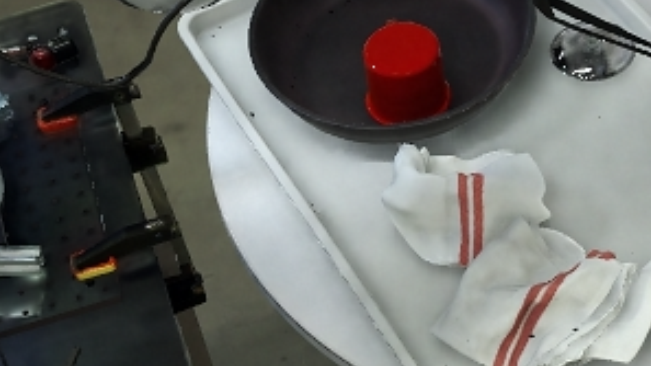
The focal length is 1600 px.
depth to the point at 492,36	1.77 metres
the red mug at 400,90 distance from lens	1.66 metres
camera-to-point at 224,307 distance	2.52 metres
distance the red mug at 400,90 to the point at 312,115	0.09 metres
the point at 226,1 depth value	1.84 metres
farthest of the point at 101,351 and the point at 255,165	The point at 255,165
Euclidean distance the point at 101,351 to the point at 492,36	0.59 metres
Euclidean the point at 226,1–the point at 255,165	0.23 metres
